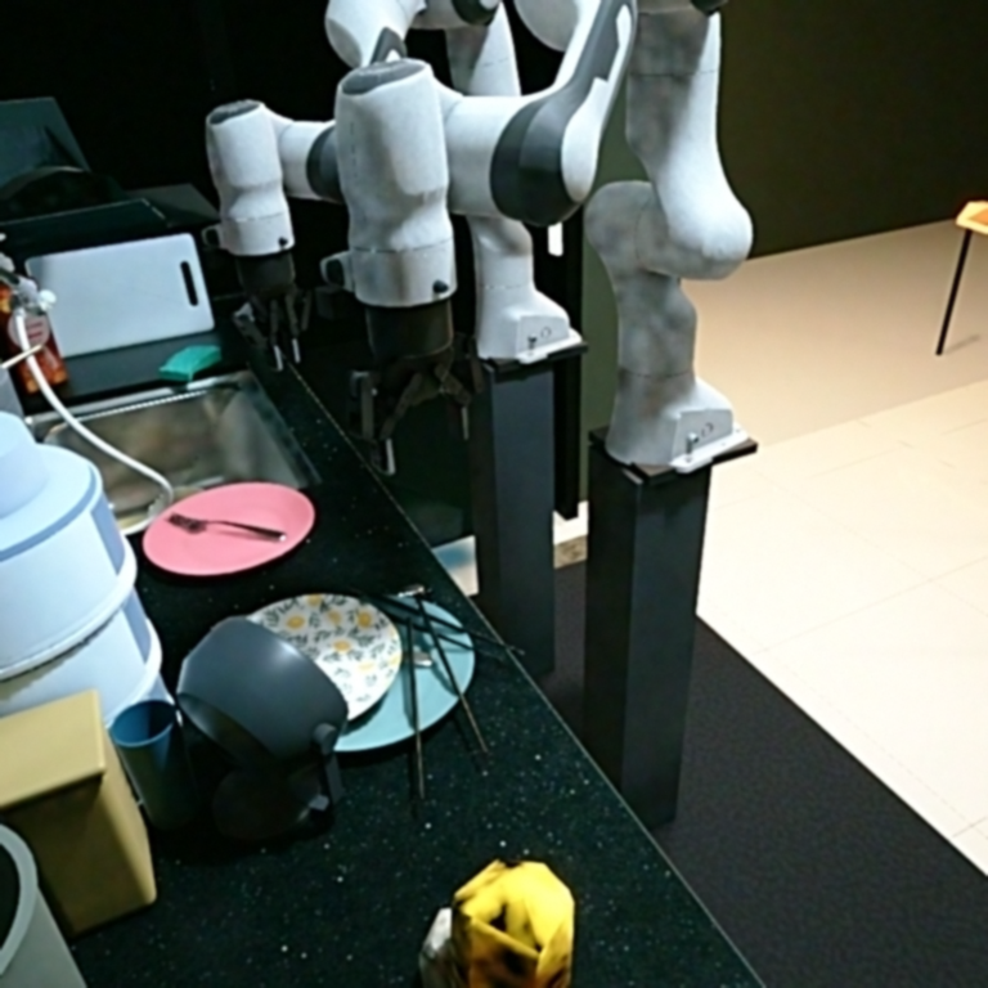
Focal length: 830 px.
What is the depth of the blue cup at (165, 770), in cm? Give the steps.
Actual size ≈ 12.0 cm
Edge pixels: (134, 703), (189, 821)
Size in pixels = √((189 − 134)² + (821 − 703)²) = 130 px
Depth = focal length × actual size ÷ size in pixels = 830 × 12.0 ÷ 130 = 76.6 cm
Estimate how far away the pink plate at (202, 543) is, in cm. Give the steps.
Actual size ≈ 22.5 cm
Edge pixels: (144, 550), (312, 508)
Size in pixels = √((312 − 144)² + (550 − 508)²) = 173 px
Depth = focal length × actual size ÷ size in pixels = 830 × 22.5 ÷ 173 = 107.9 cm
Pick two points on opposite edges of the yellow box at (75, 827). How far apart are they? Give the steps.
Actual size ≈ 18.4 cm
Edge pixels: (34, 707), (109, 923)
Size in pixels = √((109 − 34)² + (923 − 707)²) = 229 px
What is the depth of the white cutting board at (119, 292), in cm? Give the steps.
Actual size ≈ 20.9 cm
Edge pixels: (110, 245), (129, 344)
Size in pixels = √((129 − 110)² + (344 − 245)²) = 101 px
Depth = focal length × actual size ÷ size in pixels = 830 × 20.9 ÷ 101 = 171.8 cm
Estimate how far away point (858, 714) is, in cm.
194.7
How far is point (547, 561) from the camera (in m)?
1.922
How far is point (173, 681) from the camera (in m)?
0.908
